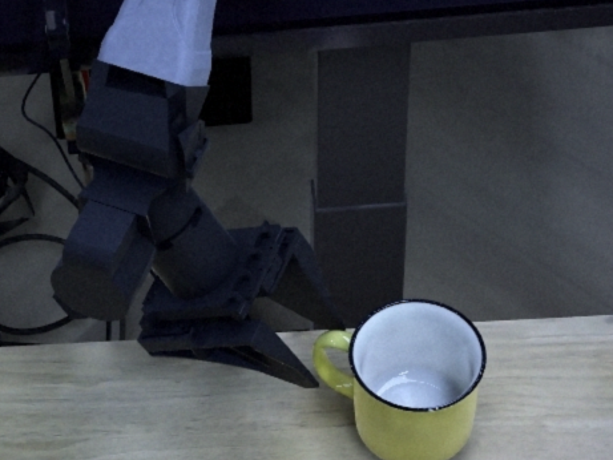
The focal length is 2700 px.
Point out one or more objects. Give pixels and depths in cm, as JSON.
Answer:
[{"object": "yellow cup", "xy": [442, 362], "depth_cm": 194.6}]

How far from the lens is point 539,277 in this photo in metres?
2.90

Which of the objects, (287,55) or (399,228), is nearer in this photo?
(399,228)

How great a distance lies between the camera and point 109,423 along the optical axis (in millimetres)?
1947

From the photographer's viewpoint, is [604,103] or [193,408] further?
[604,103]

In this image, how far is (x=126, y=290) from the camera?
5.861 feet

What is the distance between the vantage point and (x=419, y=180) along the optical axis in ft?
9.80

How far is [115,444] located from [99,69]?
30.9 centimetres

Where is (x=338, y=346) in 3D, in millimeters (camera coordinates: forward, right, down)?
(1900, 22, 82)

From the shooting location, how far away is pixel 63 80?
2094mm

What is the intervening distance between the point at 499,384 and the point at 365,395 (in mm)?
134

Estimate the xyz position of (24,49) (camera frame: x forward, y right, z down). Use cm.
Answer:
(206.1, -21.5, -13.8)

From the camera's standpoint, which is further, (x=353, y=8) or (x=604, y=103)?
(x=604, y=103)

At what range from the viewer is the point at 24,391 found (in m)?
1.96

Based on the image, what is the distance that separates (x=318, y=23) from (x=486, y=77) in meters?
1.03

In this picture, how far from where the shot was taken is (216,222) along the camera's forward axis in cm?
186.8

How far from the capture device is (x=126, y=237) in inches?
70.13

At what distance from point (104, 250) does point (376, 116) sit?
1.792 ft
